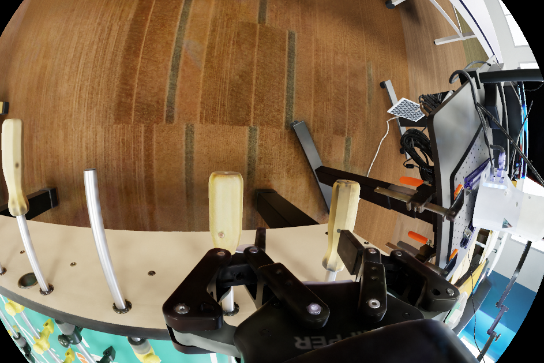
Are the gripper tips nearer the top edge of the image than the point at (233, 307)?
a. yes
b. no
a
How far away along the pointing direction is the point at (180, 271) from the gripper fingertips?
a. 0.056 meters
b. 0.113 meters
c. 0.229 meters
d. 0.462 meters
b
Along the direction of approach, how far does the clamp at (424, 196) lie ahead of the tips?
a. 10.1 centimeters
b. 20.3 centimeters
b
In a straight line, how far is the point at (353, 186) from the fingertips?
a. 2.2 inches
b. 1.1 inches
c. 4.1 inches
c
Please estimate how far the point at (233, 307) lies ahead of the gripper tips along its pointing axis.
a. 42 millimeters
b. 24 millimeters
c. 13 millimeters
a
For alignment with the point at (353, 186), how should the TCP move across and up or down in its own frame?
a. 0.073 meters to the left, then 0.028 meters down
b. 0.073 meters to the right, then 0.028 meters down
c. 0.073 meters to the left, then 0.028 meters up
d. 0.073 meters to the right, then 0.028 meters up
d
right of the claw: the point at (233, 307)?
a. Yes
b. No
b
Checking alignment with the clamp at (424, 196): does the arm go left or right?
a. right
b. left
a
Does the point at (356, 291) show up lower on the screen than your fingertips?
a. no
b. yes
b
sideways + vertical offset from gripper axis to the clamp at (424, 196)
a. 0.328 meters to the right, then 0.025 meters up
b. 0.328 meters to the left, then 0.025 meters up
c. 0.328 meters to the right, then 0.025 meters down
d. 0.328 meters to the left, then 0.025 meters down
c
